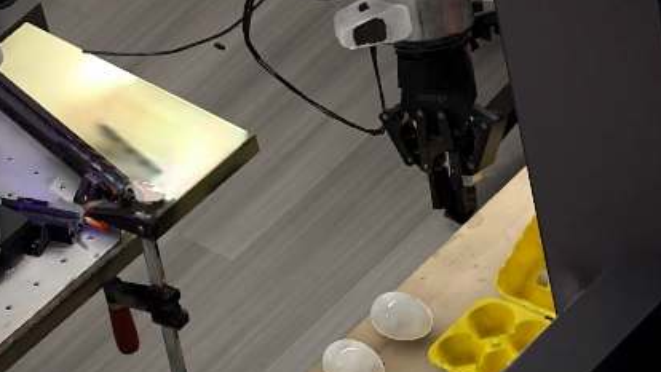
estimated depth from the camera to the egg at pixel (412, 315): 12.3ft
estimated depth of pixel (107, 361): 17.0ft
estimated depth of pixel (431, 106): 12.1ft
